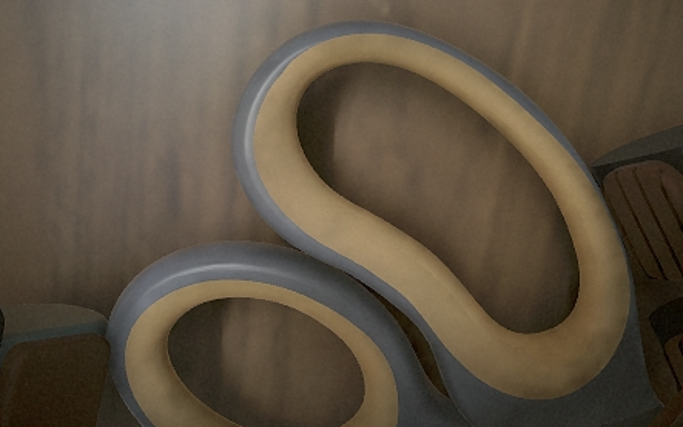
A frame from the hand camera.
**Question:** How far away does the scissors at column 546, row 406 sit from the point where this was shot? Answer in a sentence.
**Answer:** The camera sees the scissors at column 546, row 406 at a depth of 11.1 centimeters.

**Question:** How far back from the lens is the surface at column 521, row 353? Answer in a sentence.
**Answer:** Relative to the camera, the surface at column 521, row 353 sits at a depth of 11.2 centimeters.

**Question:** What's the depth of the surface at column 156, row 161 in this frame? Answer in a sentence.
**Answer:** The surface at column 156, row 161 lies at roughly 12.9 centimeters from the camera.

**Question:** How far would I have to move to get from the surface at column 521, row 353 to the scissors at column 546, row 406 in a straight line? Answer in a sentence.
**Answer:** Taking depth into account, the surface at column 521, row 353 and the scissors at column 546, row 406 are 0.9 centimeters apart.

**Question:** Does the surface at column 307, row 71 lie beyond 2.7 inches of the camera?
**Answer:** yes

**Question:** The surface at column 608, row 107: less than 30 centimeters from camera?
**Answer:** yes

